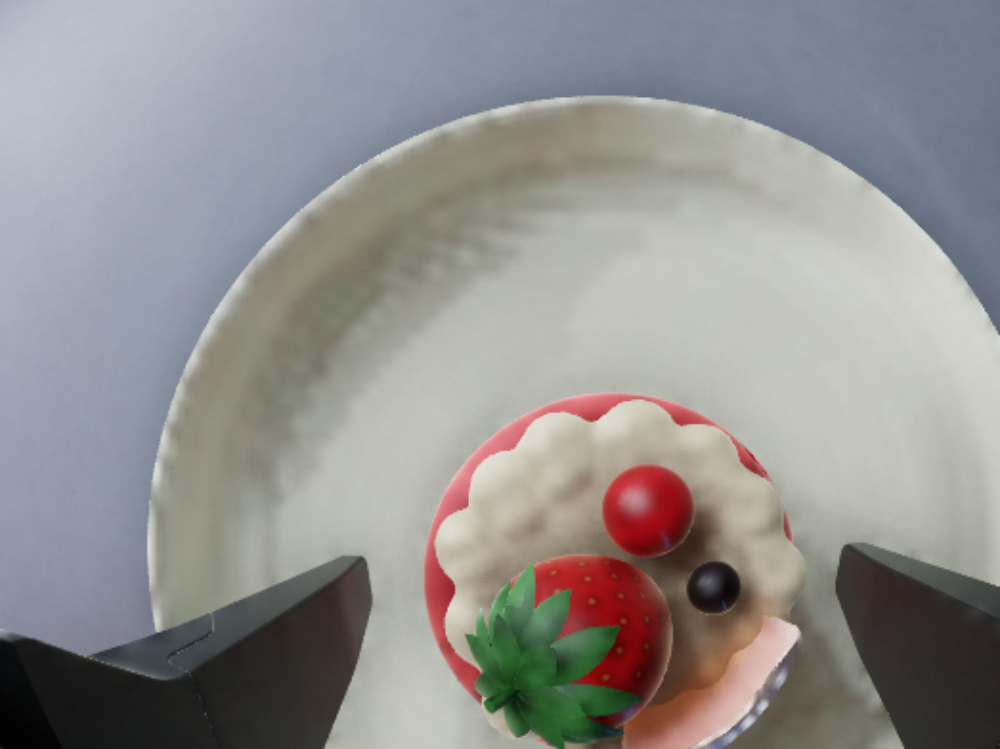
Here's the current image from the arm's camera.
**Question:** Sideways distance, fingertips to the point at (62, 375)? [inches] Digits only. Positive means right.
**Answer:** -6.2

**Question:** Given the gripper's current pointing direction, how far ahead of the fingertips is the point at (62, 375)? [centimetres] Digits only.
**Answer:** 4.6

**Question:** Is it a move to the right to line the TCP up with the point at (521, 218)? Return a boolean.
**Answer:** false

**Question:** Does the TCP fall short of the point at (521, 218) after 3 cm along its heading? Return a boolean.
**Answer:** true

